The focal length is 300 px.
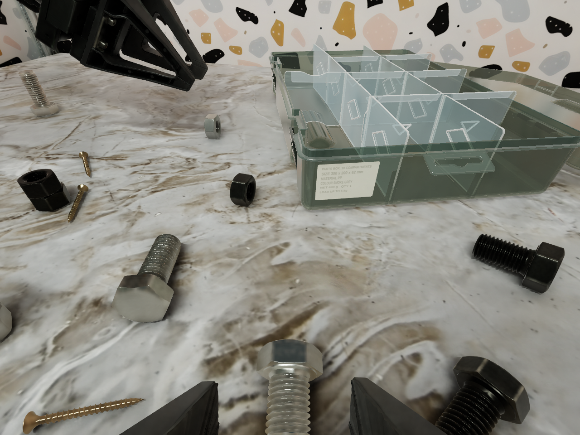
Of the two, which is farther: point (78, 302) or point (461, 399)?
point (78, 302)

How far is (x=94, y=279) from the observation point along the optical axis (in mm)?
170

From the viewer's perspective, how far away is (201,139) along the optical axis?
31.3 centimetres

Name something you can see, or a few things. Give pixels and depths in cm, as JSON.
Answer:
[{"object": "silver screw", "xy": [288, 405], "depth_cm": 10.5}, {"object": "silver nut", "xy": [212, 128], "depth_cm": 30.0}, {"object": "black nut", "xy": [47, 186], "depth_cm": 20.8}, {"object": "grey compartment container", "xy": [471, 135], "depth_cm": 22.1}]

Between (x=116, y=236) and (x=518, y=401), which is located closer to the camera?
(x=518, y=401)

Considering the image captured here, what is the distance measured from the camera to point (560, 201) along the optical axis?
0.759 ft

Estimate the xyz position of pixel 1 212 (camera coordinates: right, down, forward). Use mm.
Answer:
(-207, -4, 217)

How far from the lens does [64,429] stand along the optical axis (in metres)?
0.114

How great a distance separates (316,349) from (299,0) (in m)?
0.581

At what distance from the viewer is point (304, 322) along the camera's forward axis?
0.150 m

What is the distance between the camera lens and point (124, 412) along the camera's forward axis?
11.9 centimetres

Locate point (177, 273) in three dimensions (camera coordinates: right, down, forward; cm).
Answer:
(-6.5, 3.2, 17.4)

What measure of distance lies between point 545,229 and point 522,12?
0.447 m

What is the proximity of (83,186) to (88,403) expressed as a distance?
0.549 ft

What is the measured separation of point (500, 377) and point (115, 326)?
16.6 cm

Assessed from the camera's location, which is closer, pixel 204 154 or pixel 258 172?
pixel 258 172

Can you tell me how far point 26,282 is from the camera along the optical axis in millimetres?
168

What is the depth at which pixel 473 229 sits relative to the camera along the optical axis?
0.673 ft
